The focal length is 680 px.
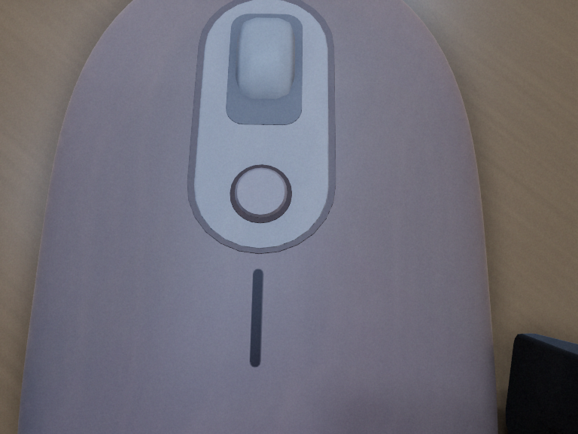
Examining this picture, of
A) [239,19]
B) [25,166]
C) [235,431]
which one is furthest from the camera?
[25,166]

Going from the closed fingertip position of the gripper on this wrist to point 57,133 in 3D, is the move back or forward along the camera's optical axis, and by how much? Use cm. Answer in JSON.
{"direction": "forward", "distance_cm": 2.0}

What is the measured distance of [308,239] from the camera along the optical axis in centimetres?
8.1

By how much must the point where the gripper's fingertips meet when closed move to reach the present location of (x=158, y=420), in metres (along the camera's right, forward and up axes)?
(-0.004, -0.021, 0.000)

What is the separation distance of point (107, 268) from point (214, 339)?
16 millimetres

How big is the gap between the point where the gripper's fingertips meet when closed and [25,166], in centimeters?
4.9

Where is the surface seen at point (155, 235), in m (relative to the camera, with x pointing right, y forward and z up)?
(-0.016, 0.082, -0.002)

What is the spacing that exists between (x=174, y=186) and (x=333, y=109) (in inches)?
0.89

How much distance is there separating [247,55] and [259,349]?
1.50 inches

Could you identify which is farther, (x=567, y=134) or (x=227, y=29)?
(x=567, y=134)

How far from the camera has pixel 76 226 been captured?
85 millimetres

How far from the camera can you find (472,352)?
8.1 cm

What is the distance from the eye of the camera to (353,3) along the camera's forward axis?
96 millimetres

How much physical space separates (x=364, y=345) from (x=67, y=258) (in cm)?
3.8

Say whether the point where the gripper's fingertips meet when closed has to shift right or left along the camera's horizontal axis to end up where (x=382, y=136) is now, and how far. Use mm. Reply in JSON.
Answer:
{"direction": "right", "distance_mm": 23}

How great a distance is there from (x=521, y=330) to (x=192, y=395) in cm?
5.7

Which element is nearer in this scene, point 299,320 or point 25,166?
point 299,320

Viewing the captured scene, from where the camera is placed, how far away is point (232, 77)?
0.089m

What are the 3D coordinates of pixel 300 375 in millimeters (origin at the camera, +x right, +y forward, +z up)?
(1, 75, -18)

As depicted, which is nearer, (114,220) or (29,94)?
(114,220)

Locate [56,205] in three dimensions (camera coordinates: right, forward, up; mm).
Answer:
(-30, 88, 2)

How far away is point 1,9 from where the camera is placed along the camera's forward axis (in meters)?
0.122

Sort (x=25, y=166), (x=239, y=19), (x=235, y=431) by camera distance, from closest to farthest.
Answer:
(x=235, y=431) → (x=239, y=19) → (x=25, y=166)

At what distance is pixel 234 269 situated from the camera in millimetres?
79

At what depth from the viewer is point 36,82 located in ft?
0.386

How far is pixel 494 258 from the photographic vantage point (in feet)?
0.359
